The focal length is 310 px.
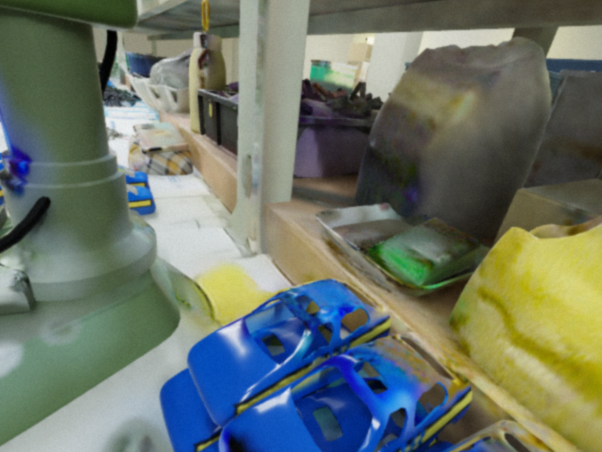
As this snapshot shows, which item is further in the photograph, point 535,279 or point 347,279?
point 347,279

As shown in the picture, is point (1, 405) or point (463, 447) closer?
point (463, 447)

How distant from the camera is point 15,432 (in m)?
0.16

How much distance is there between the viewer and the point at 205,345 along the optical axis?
0.17 meters

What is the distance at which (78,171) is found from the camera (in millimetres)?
190

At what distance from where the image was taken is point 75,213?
0.639 ft

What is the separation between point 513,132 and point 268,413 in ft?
1.00

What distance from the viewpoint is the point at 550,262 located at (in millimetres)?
148

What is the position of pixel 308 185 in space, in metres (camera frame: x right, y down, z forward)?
(0.010, -0.054, 0.421)

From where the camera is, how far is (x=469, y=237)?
0.806 ft

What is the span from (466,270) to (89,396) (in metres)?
0.28

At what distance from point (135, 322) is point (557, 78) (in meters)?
0.72

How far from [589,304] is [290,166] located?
26.8 centimetres

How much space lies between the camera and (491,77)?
0.27 meters

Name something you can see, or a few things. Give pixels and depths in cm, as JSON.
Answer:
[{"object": "black cord", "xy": [42, 202], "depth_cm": 18.3}]

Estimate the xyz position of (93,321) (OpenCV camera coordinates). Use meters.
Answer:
(-0.126, 0.058, 0.191)

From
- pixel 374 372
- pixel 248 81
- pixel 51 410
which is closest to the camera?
pixel 51 410

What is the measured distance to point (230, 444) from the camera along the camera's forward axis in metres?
0.13
